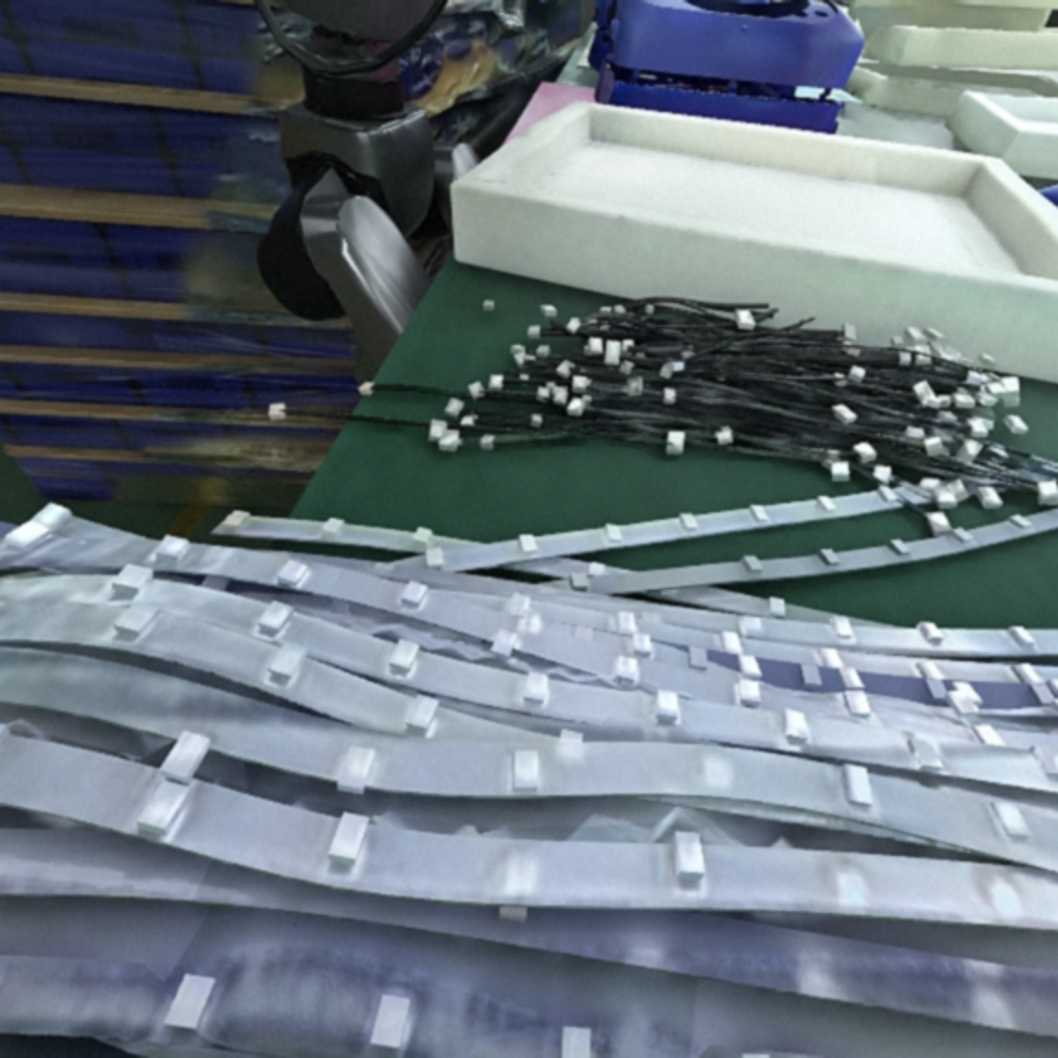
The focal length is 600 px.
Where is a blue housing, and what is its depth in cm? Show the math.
Position in the image: (706, 35)
Endpoints: (613, 47), (863, 47)
Size in the image = 863 - 613 = 250 px
Actual size ≈ 22.1 cm
Depth = focal length · actual size / size in the image = 600 · 22.1 / 250 = 53.0 cm
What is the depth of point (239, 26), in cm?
67.5
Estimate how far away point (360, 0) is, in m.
0.455
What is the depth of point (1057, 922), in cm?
10.3
